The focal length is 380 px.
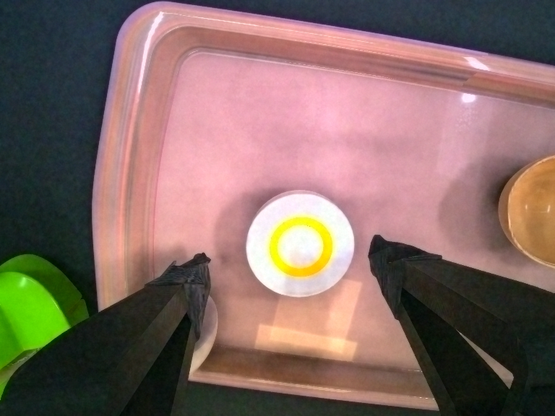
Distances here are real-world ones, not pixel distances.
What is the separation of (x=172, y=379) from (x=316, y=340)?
0.08 metres

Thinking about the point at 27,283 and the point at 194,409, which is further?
the point at 194,409

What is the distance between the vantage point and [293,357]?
0.17m

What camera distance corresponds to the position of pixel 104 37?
0.14m

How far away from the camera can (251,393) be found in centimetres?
18.3

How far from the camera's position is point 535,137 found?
155mm

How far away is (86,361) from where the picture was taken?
73 mm

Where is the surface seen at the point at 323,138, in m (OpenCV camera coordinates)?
(0.018, -0.028, 0.153)

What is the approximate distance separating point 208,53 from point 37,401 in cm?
12.1

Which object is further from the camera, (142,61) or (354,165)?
(354,165)

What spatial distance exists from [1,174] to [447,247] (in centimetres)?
18.9

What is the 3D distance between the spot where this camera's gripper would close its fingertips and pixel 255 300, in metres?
0.04

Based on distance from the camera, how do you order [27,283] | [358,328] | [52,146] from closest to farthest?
[27,283], [52,146], [358,328]

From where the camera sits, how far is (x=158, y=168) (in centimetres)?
15.4

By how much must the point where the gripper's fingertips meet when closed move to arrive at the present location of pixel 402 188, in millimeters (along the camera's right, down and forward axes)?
(48, -26, 13)

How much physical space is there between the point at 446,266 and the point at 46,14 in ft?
0.54

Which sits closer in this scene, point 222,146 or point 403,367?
point 222,146

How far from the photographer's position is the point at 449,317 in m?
0.09

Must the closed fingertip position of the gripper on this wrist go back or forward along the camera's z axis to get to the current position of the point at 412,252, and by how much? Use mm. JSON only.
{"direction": "back", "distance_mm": 22}

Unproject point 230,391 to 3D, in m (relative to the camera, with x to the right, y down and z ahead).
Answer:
(-0.022, 0.088, 0.182)

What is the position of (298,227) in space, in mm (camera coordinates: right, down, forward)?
(7, 7, 134)

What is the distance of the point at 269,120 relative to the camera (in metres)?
0.15

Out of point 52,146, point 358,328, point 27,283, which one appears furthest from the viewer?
point 358,328

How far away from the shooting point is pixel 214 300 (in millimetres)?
168

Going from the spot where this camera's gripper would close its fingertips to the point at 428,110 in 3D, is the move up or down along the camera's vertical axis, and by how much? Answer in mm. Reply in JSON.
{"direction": "up", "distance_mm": 57}

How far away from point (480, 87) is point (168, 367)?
148 millimetres

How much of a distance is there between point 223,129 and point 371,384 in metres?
0.13
